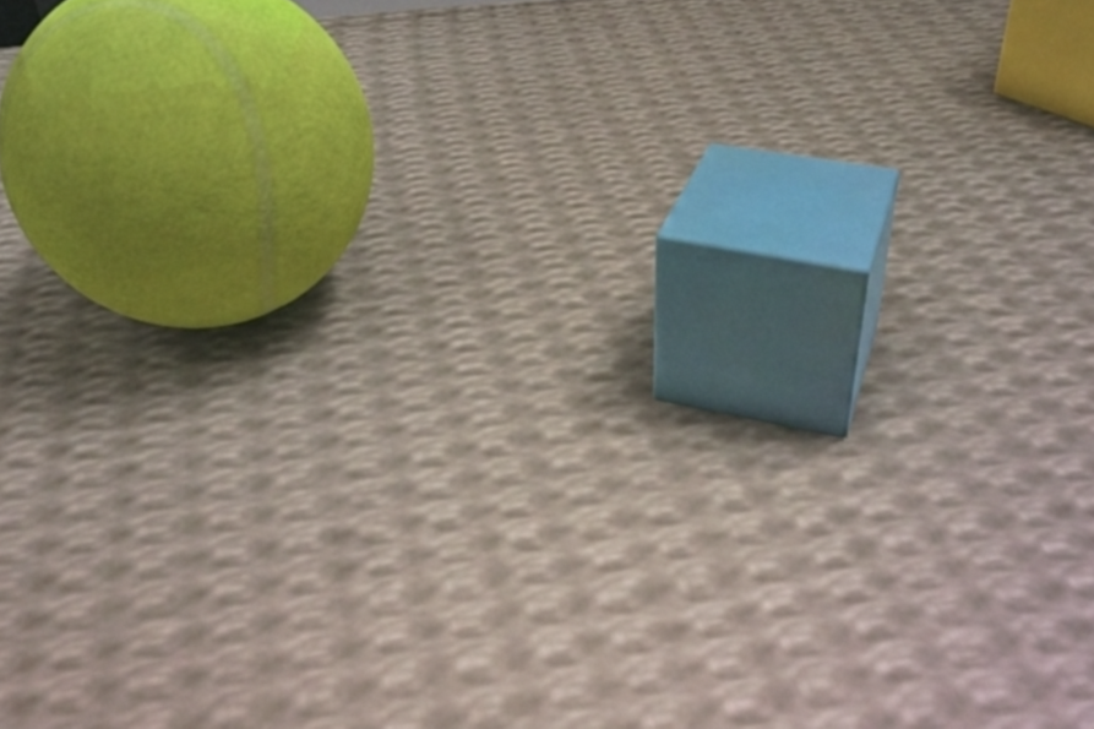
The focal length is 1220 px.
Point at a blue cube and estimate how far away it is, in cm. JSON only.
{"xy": [785, 255], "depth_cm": 19.5}
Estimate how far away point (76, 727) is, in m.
0.167
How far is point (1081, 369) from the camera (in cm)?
22.6
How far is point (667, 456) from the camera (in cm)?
20.9
